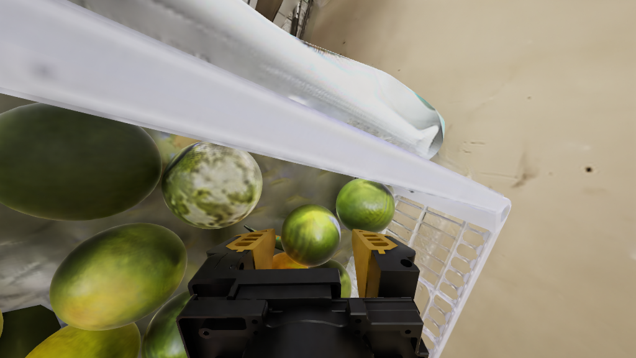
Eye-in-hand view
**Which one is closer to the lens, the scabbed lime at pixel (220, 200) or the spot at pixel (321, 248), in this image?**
The scabbed lime at pixel (220, 200)

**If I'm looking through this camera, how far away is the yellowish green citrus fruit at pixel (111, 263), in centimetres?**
9.7 cm

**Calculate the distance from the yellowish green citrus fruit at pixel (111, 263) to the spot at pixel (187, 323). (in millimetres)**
59 mm

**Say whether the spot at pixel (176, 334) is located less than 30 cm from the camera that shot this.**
Yes

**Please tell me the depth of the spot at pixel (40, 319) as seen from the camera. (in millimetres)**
125 mm

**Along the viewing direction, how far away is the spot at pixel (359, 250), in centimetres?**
13.7 cm

